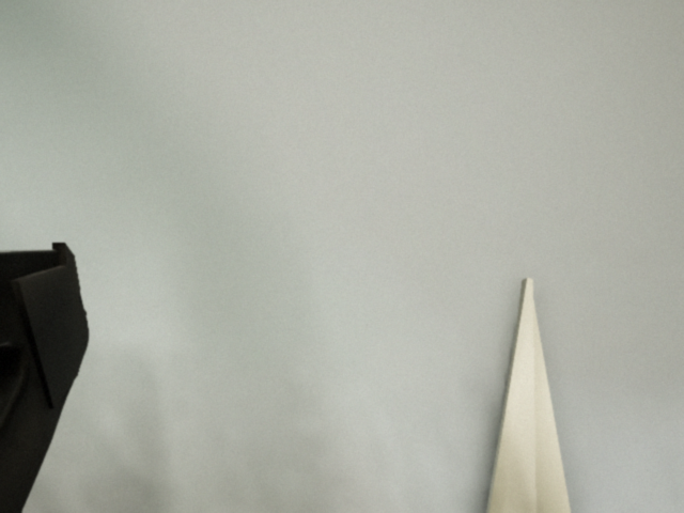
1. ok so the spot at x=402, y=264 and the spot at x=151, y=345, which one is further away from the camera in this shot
The spot at x=402, y=264.
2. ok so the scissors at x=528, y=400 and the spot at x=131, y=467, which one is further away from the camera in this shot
The scissors at x=528, y=400.
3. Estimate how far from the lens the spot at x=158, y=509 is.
13.7 cm.
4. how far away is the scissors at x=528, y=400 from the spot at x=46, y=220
15.0 cm.
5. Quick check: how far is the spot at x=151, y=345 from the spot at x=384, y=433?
7.1 cm.
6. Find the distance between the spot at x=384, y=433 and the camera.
15.5 cm.
